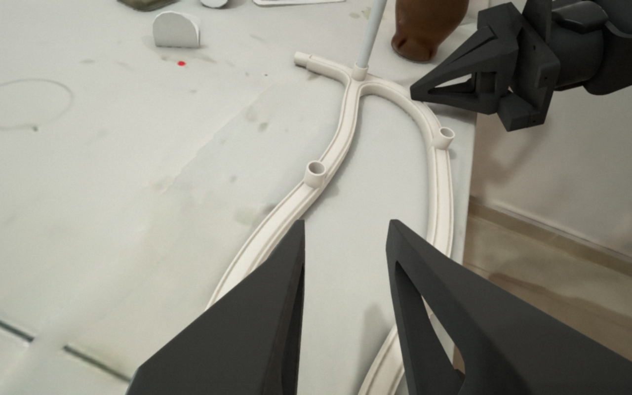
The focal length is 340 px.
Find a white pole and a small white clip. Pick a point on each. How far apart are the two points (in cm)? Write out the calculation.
White pole: pixel (363, 63), depth: about 32.4 cm
Small white clip: pixel (176, 32), depth: about 33.4 cm
Difference across the image: about 18.3 cm
Depth difference = 33.4 - 32.4 = 1.0 cm
Total distance = sqrt(difference across the image^2 + depth difference^2) = sqrt(18.3^2 + 1.0^2) = 18.3 cm
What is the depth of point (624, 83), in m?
0.284
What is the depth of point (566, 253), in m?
1.203
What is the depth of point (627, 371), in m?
0.049
